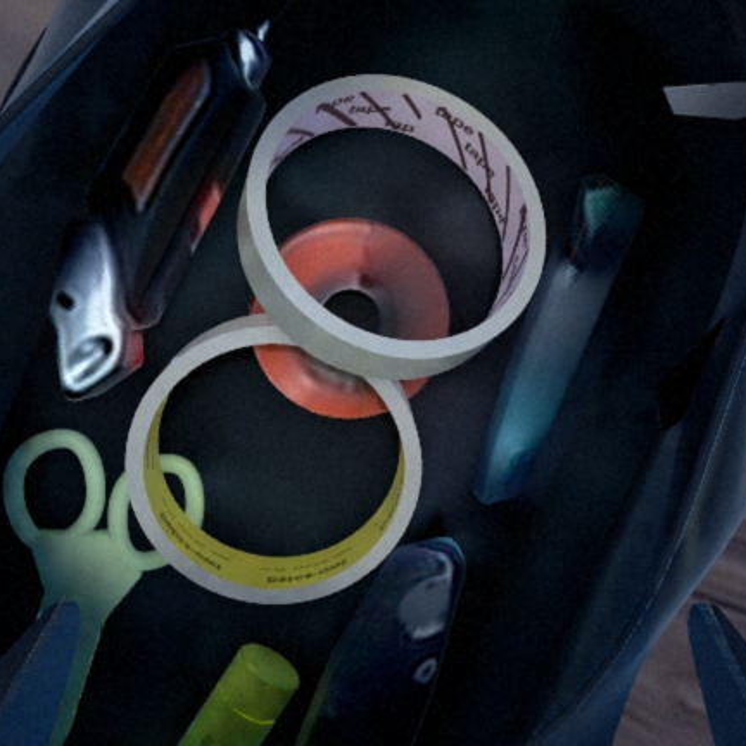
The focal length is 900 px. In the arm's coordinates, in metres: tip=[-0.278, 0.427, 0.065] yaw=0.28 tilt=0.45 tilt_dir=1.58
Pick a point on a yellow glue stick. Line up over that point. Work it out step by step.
Yellow glue stick: pixel (235, 696)
Going straight down, the gripper lands at: (337, 401)
Error right in the picture ≈ -0.037 m
Error up in the picture ≈ -0.102 m
Picture right, in the arm's axes = (cos(yaw), sin(yaw)) = (cos(0.28), sin(0.28)) = (0.961, 0.276)
Picture up, in the arm's axes = (-sin(yaw), cos(yaw)) = (-0.276, 0.961)
Move = error right · picture right + error up · picture up = -0.037 · (0.961, 0.276) + (-0.102) · (-0.276, 0.961) = (-0.007, -0.108) m
New position = tip + move = (-0.278, 0.427) + (-0.007, -0.108) = (-0.285, 0.319) m
Distance to move = √((-0.007)² + (-0.108)²) = 0.108 m
Already lined up (within 0.02 m)? 0.108 ≥ 0.02, so no
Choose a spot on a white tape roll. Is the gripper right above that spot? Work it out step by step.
White tape roll: pixel (404, 102)
Going straight down, the gripper lands at: (337, 401)
Error right in the picture ≈ 0.023 m
Error up in the picture ≈ 0.099 m
Picture right, in the arm's axes = (cos(yaw), sin(yaw)) = (cos(0.28), sin(0.28)) = (0.961, 0.276)
Picture up, in the arm's axes = (-sin(yaw), cos(yaw)) = (-0.276, 0.961)
Move = error right · picture right + error up · picture up = 0.023 · (0.961, 0.276) + 0.099 · (-0.276, 0.961) = (-0.005, 0.101) m
New position = tip + move = (-0.278, 0.427) + (-0.005, 0.101) = (-0.283, 0.528) m
Distance to move = √((-0.005)² + 0.101²) = 0.101 m
Lined up (within 0.02 m)? 0.101 ≥ 0.02, so no
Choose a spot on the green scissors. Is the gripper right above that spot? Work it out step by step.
Green scissors: pixel (80, 575)
Going straight down, the gripper lands at: (337, 401)
Error right in the picture ≈ -0.090 m
Error up in the picture ≈ -0.061 m
Picture right, in the arm's axes = (cos(yaw), sin(yaw)) = (cos(0.28), sin(0.28)) = (0.961, 0.276)
Picture up, in the arm's axes = (-sin(yaw), cos(yaw)) = (-0.276, 0.961)
Move = error right · picture right + error up · picture up = -0.090 · (0.961, 0.276) + (-0.061) · (-0.276, 0.961) = (-0.070, -0.083) m
New position = tip + move = (-0.278, 0.427) + (-0.070, -0.083) = (-0.348, 0.344) m
Distance to move = √((-0.070)² + (-0.083)²) = 0.109 m
Lined up (within 0.02 m)? 0.109 ≥ 0.02, so no
